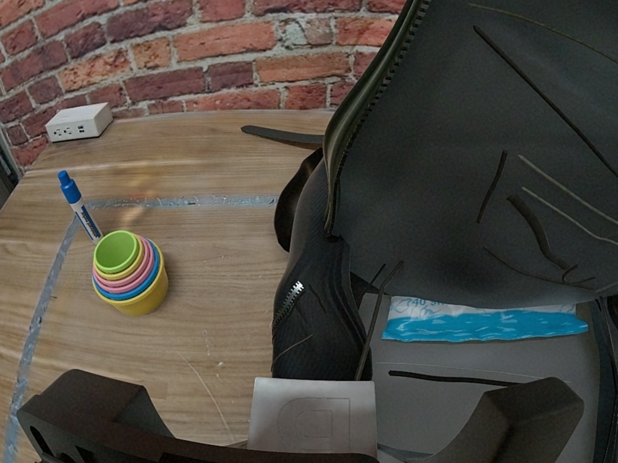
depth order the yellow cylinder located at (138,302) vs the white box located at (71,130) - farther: The white box.
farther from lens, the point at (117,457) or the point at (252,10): The point at (252,10).
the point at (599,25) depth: 2.4 in.
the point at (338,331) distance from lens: 8.4 in.
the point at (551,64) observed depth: 3.3 in.
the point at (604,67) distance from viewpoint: 3.1 in.
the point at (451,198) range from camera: 6.7 in.
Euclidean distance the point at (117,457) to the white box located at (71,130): 27.3 in.
